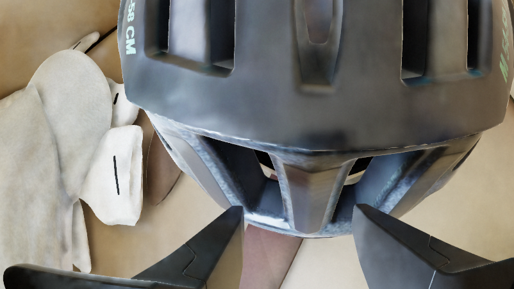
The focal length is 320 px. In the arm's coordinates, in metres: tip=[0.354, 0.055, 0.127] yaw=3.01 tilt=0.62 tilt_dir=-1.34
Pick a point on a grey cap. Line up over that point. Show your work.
Grey cap: pixel (13, 155)
Spot straight below the gripper: (308, 221)
Offset right in the picture ~ -0.247 m
Offset up in the picture ~ 0.048 m
Picture right, in the arm's axes = (cos(yaw), sin(yaw)) = (cos(3.01), sin(3.01)) = (-0.991, 0.131)
Picture up, in the arm's axes = (-sin(yaw), cos(yaw)) = (-0.131, -0.991)
Move = offset right * picture right + offset up * picture up = -0.247 * (-0.991, 0.131) + 0.048 * (-0.131, -0.991) = (0.238, -0.080) m
Goal = tip + move = (0.354, 0.055) + (0.238, -0.080) = (0.592, -0.025) m
Length of the move = sqrt(0.238**2 + (-0.080)**2) = 0.251 m
Lined up before moving (within 0.02 m)? 0.251 >= 0.02, so no
